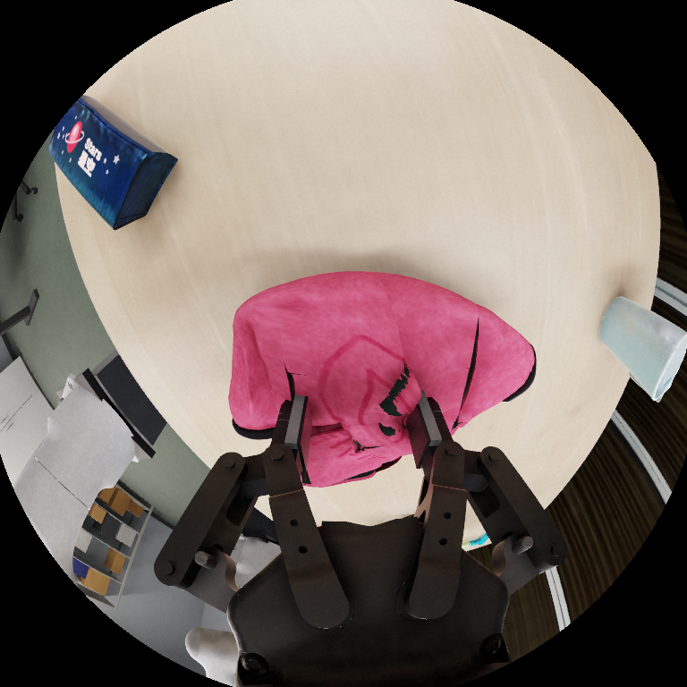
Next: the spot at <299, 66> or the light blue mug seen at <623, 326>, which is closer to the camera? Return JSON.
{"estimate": "spot at <299, 66>"}
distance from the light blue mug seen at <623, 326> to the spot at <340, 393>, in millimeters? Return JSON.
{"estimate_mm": 290}
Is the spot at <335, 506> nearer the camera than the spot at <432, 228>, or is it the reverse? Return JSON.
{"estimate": "spot at <432, 228>"}
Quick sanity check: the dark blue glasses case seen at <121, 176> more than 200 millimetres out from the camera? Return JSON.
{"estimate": false}
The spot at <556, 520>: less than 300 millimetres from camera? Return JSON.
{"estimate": false}
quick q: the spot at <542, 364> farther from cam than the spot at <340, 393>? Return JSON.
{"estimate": true}
